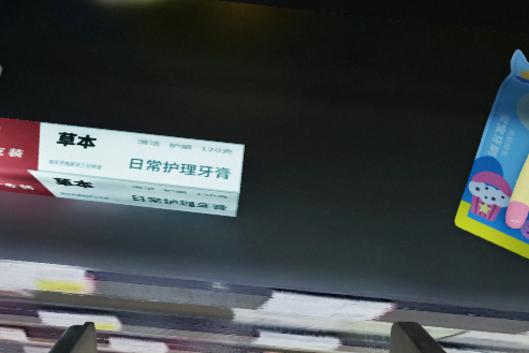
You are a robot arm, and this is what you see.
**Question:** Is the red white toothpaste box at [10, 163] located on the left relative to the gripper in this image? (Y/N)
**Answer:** Y

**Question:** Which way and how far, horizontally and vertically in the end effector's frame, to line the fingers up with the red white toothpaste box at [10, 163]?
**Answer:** left: 0.162 m / up: 0.032 m

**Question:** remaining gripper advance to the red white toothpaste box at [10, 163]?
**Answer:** approx. 0.231 m

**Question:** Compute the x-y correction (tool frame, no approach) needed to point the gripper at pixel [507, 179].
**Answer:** right: 0.234 m / up: 0.015 m

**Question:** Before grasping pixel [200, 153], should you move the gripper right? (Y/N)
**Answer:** N

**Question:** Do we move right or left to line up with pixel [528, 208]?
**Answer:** right

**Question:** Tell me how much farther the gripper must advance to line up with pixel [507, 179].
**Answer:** approx. 0.289 m

